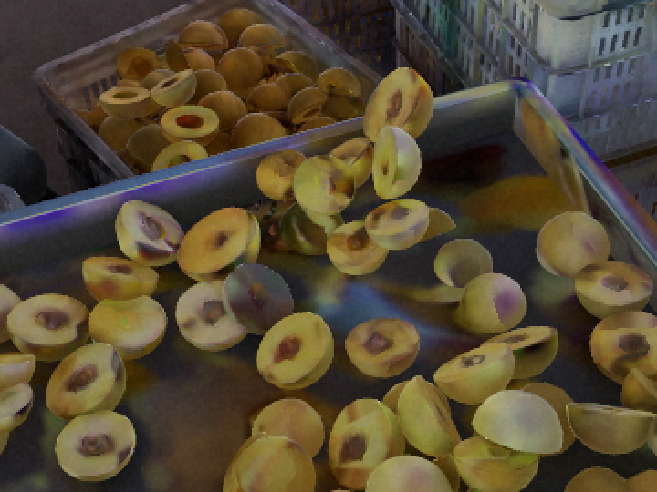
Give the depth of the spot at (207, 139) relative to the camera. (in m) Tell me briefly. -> The camera is 1.39 metres from the spot at (207, 139).
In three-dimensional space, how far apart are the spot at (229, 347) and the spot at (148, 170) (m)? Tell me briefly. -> I'd say 0.49 metres.
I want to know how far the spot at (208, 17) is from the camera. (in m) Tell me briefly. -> 1.63 metres or so.
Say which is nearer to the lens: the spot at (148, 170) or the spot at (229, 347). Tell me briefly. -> The spot at (229, 347) sits closer.
